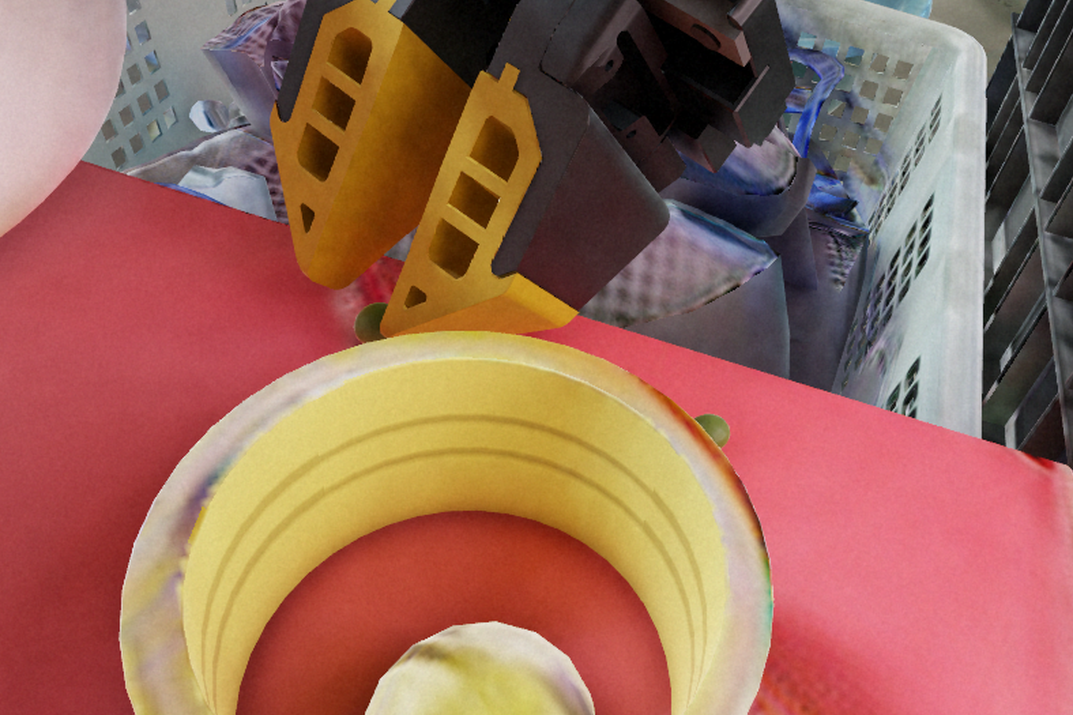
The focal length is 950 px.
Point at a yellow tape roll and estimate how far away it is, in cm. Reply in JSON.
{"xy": [323, 417], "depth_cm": 15.6}
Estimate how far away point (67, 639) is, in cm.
16.4
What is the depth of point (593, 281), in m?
0.217
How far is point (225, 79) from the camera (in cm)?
47.1
